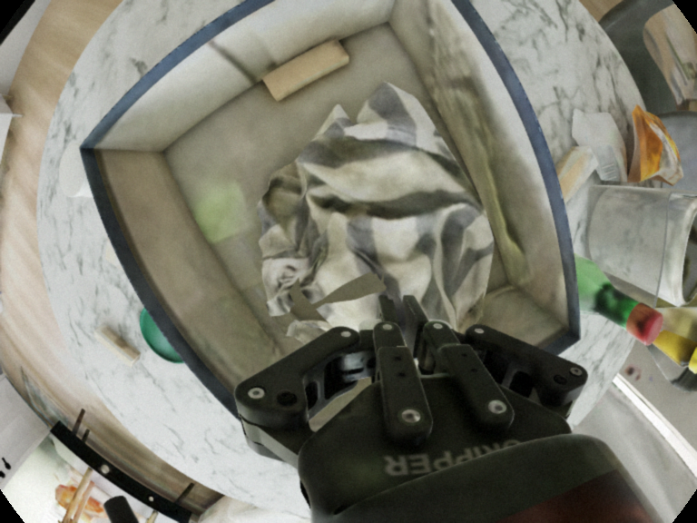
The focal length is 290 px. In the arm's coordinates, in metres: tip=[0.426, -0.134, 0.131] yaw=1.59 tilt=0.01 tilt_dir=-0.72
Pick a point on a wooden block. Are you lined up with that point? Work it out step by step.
Wooden block: pixel (291, 77)
Where the gripper would land: (376, 257)
Error right in the picture ≈ -0.081 m
Error up in the picture ≈ 0.165 m
Picture right, in the arm's axes = (cos(yaw), sin(yaw)) = (cos(1.59), sin(1.59)) = (-0.019, 1.000)
Picture up, in the arm's axes = (-sin(yaw), cos(yaw)) = (-1.000, -0.019)
Move = error right · picture right + error up · picture up = -0.081 · (-0.019, 1.000) + 0.165 · (-1.000, -0.019) = (-0.163, -0.084) m
Goal = tip + move = (0.426, -0.134) + (-0.163, -0.084) = (0.263, -0.218) m
Length of the move = √((-0.163)² + (-0.084)²) = 0.183 m
Lined up (within 0.02 m)? 0.183 ≥ 0.02, so no
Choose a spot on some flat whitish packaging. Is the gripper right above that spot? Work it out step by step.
Flat whitish packaging: pixel (585, 128)
Where the gripper would land: (376, 257)
Error right in the picture ≈ 0.243 m
Error up in the picture ≈ 0.164 m
Picture right, in the arm's axes = (cos(yaw), sin(yaw)) = (cos(1.59), sin(1.59)) = (-0.019, 1.000)
Picture up, in the arm's axes = (-sin(yaw), cos(yaw)) = (-1.000, -0.019)
Move = error right · picture right + error up · picture up = 0.243 · (-0.019, 1.000) + 0.164 · (-1.000, -0.019) = (-0.169, 0.240) m
Goal = tip + move = (0.426, -0.134) + (-0.169, 0.240) = (0.257, 0.106) m
Length of the move = √((-0.169)² + 0.240²) = 0.294 m
Lined up (within 0.02 m)? 0.294 ≥ 0.02, so no
